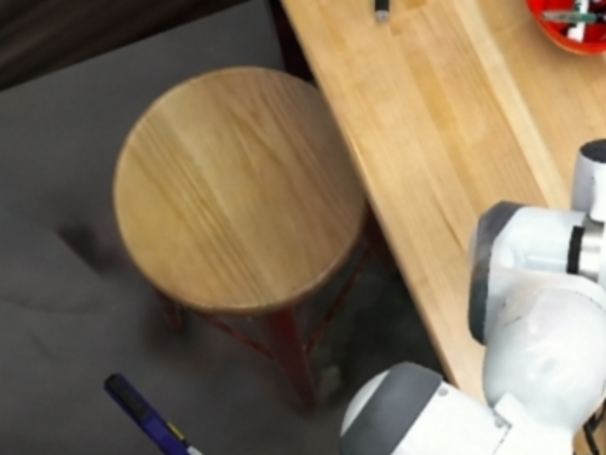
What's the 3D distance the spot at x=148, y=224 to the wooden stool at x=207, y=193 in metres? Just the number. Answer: 0.09
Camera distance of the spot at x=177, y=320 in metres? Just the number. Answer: 3.03
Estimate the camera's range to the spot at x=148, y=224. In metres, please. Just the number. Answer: 2.46
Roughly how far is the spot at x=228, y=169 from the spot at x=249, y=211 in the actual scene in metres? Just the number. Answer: 0.06
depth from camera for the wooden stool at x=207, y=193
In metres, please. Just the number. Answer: 2.46
